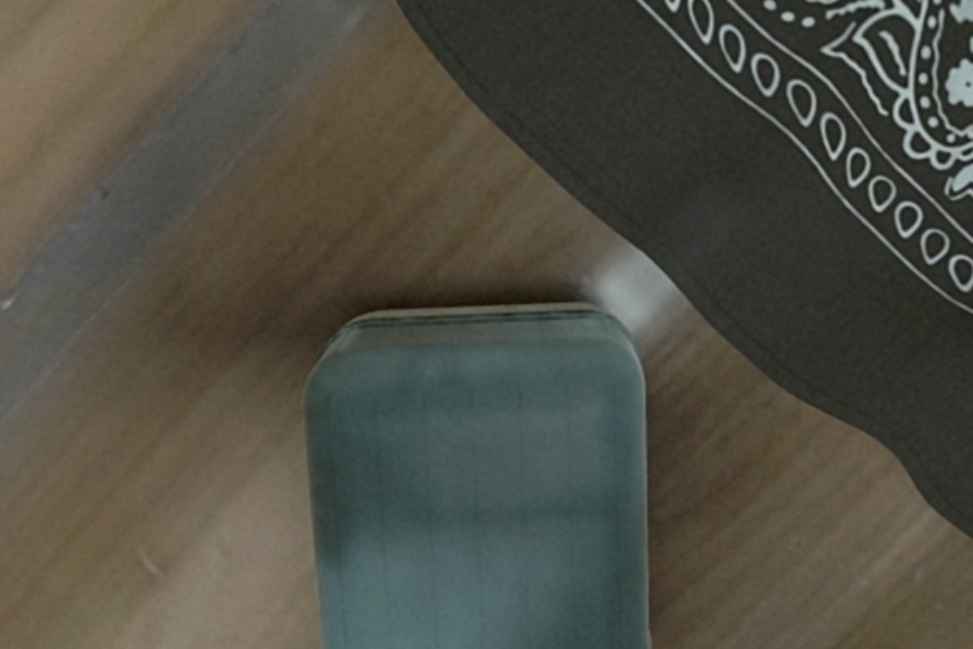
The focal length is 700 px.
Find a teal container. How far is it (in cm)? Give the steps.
Pixel: (498, 454)
Endpoints: (312, 528), (646, 520)
Size in pixels = sqrt((646 - 312)^2 + (528 - 520)^2) = 334 px
Physical size ≈ 6.9 cm
Distance = focal length * physical size / size in pixels = 700 * 6.9 / 334 = 14.5 cm
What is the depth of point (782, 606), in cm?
20.1
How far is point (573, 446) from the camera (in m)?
0.140
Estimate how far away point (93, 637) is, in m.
0.194
